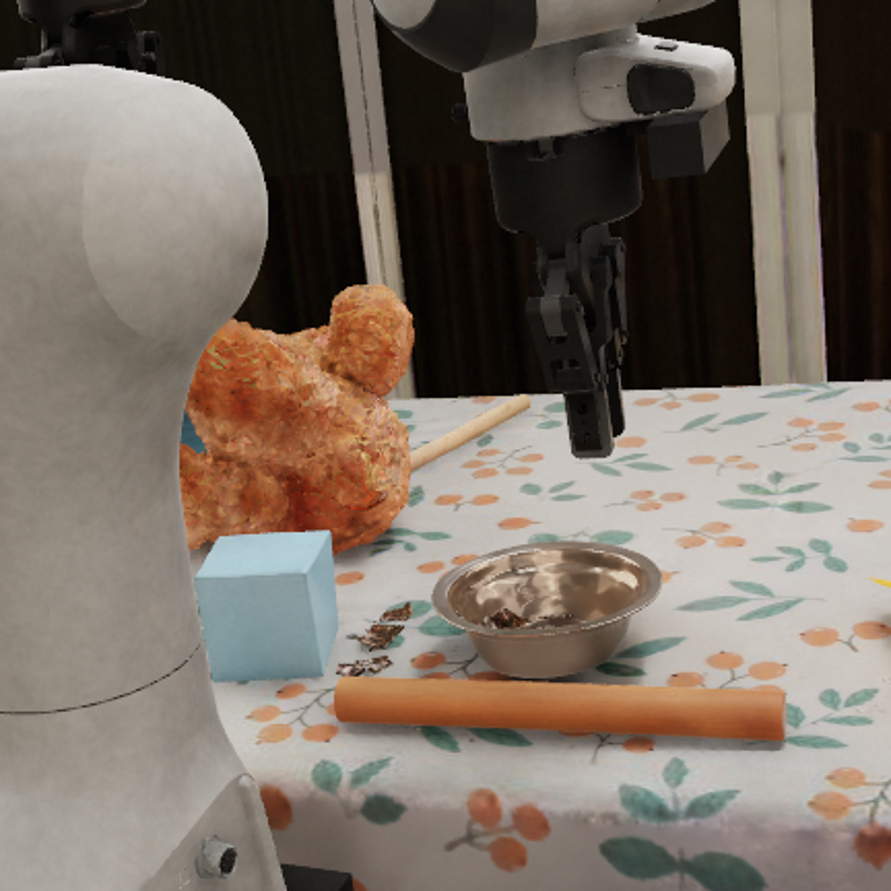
The camera is separated from the thin wooden stick @ (512, 409) by 143.3 cm.
The width across the metal bowl @ (615, 592) works out to 12.0 cm.
